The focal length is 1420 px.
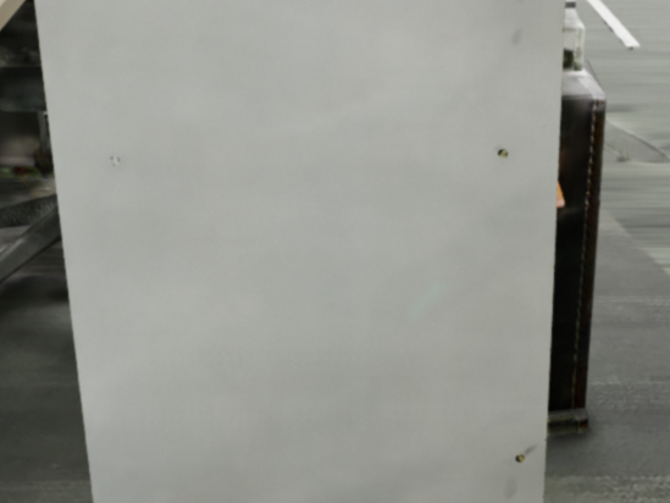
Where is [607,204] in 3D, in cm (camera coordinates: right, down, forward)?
(50.9, -8.7, 263.0)

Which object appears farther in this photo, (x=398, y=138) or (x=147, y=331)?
(x=147, y=331)

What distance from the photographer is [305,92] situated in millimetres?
817

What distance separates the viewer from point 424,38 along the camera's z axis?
31.47 inches

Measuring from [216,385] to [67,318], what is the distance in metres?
1.44

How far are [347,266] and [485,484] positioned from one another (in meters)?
0.18

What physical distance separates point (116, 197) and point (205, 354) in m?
0.12

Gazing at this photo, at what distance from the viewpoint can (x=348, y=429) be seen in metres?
0.92

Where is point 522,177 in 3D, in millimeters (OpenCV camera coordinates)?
(111, -44, 836)

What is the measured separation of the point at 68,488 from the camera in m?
1.89

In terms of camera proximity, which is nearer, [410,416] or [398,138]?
[398,138]

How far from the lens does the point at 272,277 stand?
0.87 m

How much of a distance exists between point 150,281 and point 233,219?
66 millimetres

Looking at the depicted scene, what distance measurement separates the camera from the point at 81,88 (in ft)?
2.69

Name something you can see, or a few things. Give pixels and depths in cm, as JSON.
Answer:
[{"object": "white shelf cabinet", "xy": [372, 51], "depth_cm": 80.4}, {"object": "chair", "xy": [40, 214], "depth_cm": 229.2}]

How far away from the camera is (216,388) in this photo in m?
0.91

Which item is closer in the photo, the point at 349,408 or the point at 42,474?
the point at 349,408

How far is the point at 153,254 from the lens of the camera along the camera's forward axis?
86.6 centimetres
